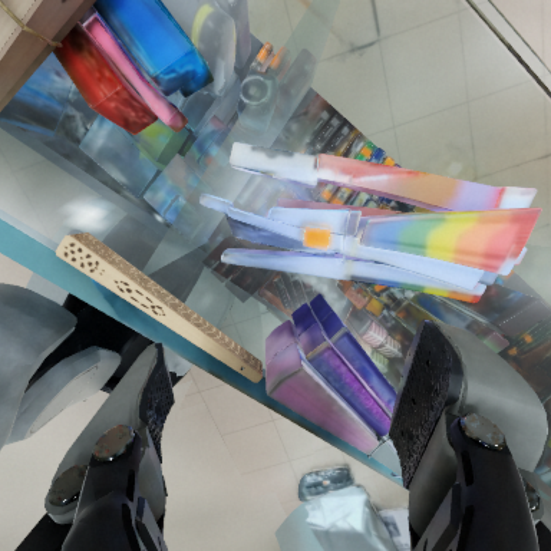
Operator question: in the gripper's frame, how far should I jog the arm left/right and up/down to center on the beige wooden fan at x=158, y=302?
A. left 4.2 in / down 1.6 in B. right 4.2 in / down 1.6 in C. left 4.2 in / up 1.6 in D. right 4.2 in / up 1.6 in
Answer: A
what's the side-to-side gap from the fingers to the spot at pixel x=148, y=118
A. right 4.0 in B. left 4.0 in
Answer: B
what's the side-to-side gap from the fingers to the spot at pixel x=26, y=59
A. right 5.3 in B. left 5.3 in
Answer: B
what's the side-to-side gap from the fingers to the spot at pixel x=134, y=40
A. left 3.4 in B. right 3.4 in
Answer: A
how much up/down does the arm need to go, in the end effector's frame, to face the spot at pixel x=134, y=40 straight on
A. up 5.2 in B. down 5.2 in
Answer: A
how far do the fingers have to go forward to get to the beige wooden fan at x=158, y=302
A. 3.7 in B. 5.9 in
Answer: A
